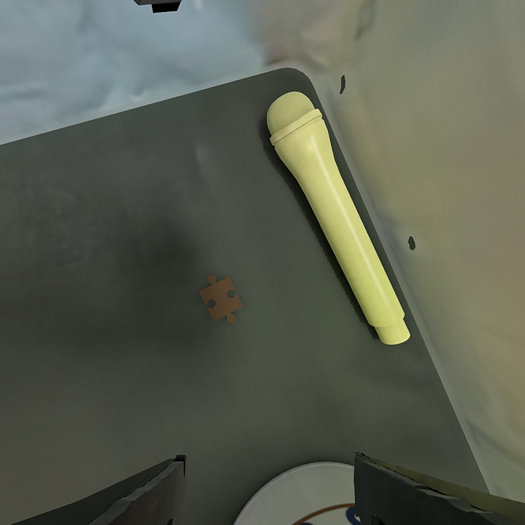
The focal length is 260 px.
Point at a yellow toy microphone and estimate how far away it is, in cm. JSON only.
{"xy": [365, 270], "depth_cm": 22.6}
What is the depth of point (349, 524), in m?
0.172
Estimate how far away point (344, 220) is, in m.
0.224
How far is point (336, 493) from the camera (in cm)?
19.9
